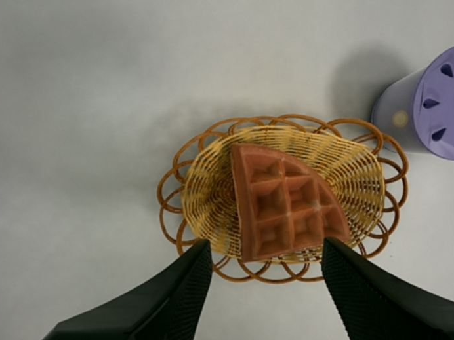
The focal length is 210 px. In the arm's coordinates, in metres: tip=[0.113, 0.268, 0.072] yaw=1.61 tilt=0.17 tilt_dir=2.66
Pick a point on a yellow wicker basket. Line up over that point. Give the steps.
Yellow wicker basket: pixel (222, 166)
Where the gripper would land: (260, 231)
Gap right in the image ≈ -0.026 m
Gap up in the image ≈ 0.042 m
Image right, in the arm's axes = (cos(yaw), sin(yaw)) = (cos(1.61), sin(1.61)) = (-0.039, 0.999)
Image up, in the arm's axes = (-sin(yaw), cos(yaw)) = (-0.999, -0.039)
Move = gap right · image right + gap up · image up = -0.026 · (-0.039, 0.999) + 0.042 · (-0.999, -0.039) = (-0.041, -0.028) m
Target = tip + move = (0.113, 0.268) + (-0.041, -0.028) = (0.072, 0.240) m
Distance to move = √((-0.041)² + (-0.028)²) = 0.050 m
Already lined up (within 0.02 m)? 0.050 ≥ 0.02, so no
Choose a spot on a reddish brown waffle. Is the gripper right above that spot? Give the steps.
Reddish brown waffle: pixel (277, 226)
Where the gripper would land: (260, 231)
Gap right in the image ≈ 0.012 m
Gap up in the image ≈ 0.003 m
Image right, in the arm's axes = (cos(yaw), sin(yaw)) = (cos(1.61), sin(1.61)) = (-0.039, 0.999)
Image up, in the arm's axes = (-sin(yaw), cos(yaw)) = (-0.999, -0.039)
Move = gap right · image right + gap up · image up = 0.012 · (-0.039, 0.999) + 0.003 · (-0.999, -0.039) = (-0.003, 0.012) m
Target = tip + move = (0.113, 0.268) + (-0.003, 0.012) = (0.110, 0.280) m
Distance to move = √((-0.003)² + 0.012²) = 0.012 m
Lined up (within 0.02 m)? 0.012 < 0.02, so yes
